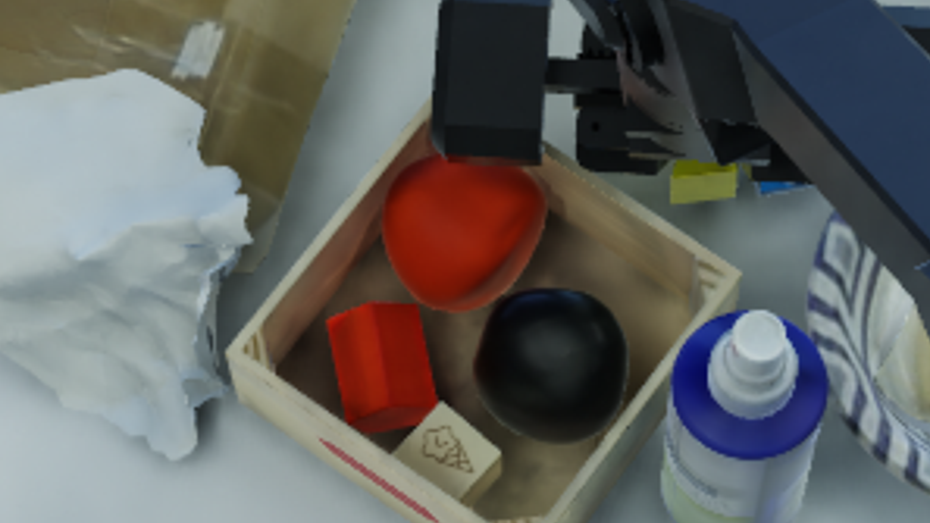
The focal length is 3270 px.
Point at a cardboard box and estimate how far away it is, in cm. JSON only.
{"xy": [255, 14], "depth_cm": 120.4}
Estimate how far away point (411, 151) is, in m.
1.196
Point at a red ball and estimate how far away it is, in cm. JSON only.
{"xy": [471, 258], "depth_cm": 118.0}
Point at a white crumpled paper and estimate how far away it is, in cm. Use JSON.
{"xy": [98, 227], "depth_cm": 116.8}
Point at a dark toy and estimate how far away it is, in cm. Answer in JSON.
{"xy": [530, 346], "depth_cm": 116.8}
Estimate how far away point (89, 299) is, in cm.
119.3
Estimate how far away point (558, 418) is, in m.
1.174
